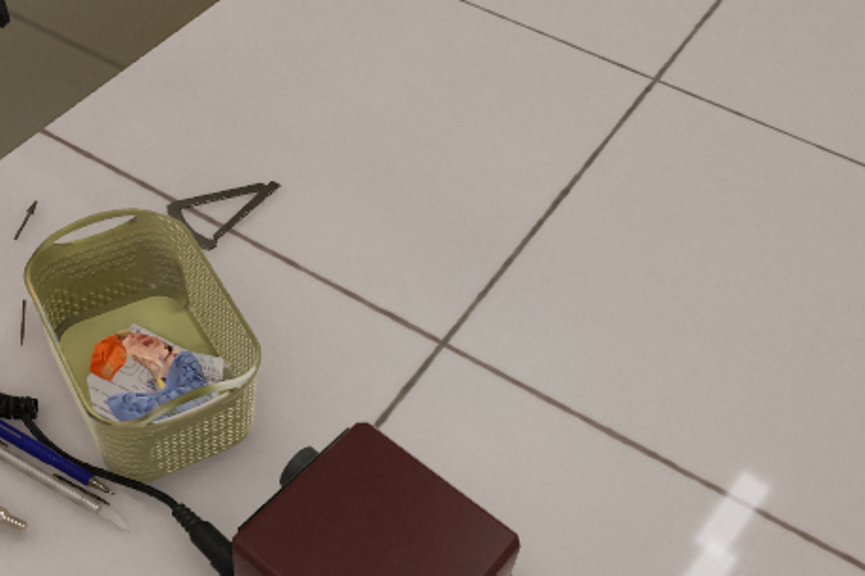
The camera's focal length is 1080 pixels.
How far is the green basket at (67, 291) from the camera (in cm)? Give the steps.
Physical size ≈ 20.8 cm
Edges: (92, 214), (207, 458)
Size in pixels = √((207 − 92)² + (458 − 214)²) = 270 px
Depth = focal length × physical size ÷ size in pixels = 1080 × 20.8 ÷ 270 = 83.2 cm
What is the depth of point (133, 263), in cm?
87.5
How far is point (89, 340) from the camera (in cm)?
86.6
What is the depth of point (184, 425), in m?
0.745
